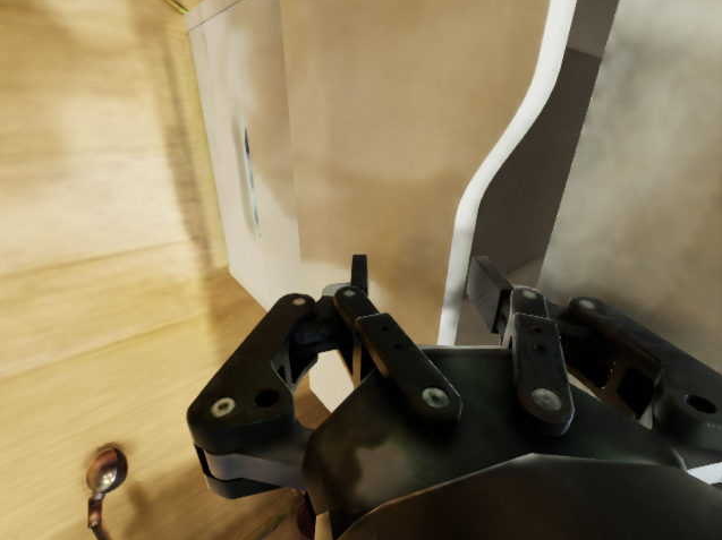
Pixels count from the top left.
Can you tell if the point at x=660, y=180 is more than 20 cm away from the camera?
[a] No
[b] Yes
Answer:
[a]
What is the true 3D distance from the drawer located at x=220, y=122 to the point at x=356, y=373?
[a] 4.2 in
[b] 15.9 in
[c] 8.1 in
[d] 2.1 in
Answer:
[b]
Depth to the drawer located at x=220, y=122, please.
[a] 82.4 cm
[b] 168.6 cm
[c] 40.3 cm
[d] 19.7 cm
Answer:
[c]
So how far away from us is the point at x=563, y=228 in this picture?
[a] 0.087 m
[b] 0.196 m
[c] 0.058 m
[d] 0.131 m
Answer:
[d]
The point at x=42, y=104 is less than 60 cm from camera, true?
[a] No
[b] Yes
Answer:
[b]
